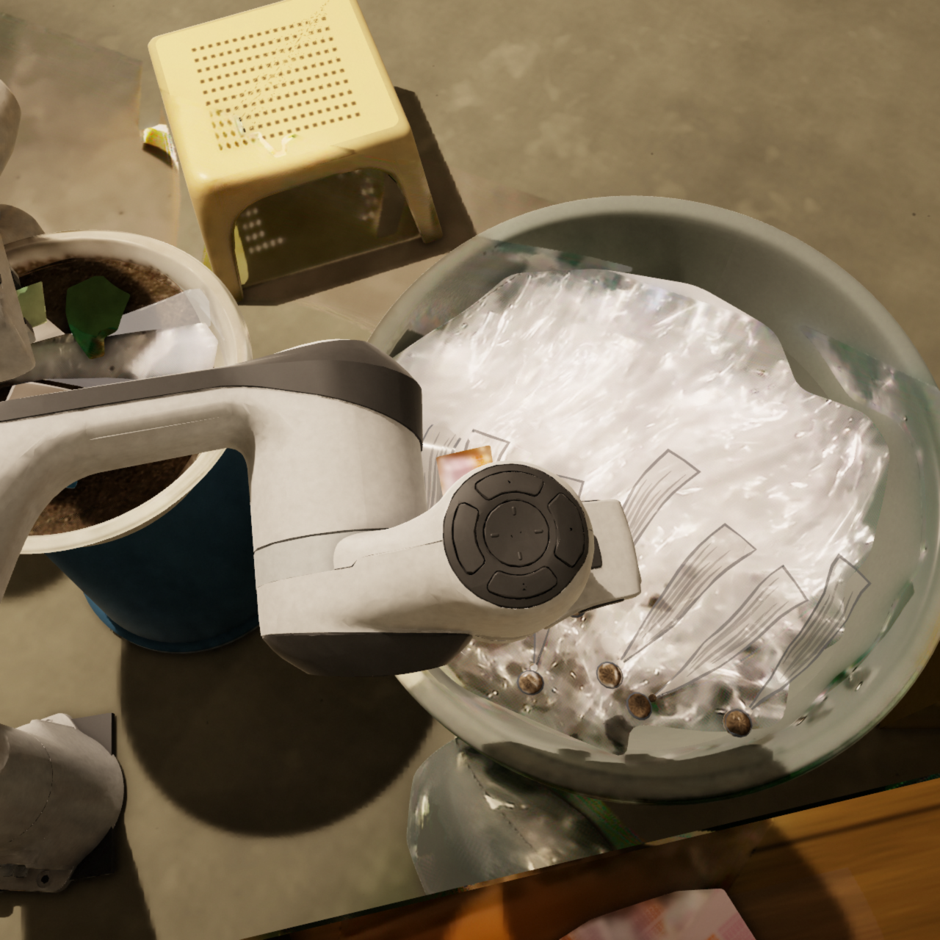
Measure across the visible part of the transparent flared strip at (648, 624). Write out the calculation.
Physical size ≈ 18.4 cm
Endpoints: (597, 676), (740, 534)
Size in pixels = √((740 − 597)² + (676 − 534)²) = 202 px
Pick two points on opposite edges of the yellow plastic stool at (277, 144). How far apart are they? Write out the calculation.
Physical size ≈ 28.0 cm
Endpoints: (183, 173), (402, 107)
Size in pixels = √((402 − 183)² + (173 − 107)²) = 229 px
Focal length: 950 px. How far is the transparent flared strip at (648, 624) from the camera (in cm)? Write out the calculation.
Depth = focal length × physical size / size in pixels = 950 × 18.4 / 202 = 86.5 cm
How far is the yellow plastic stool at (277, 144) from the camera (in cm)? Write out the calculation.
Depth = focal length × physical size / size in pixels = 950 × 28.0 / 229 = 116.2 cm
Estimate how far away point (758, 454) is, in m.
0.909
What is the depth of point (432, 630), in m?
0.475
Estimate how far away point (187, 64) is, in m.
1.230
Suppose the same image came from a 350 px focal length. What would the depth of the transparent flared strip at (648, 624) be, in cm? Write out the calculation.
Depth = focal length × physical size / size in pixels = 350 × 18.4 / 202 = 31.9 cm
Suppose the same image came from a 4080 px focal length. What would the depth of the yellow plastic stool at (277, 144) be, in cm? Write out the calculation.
Depth = focal length × physical size / size in pixels = 4080 × 28.0 / 229 = 498.9 cm
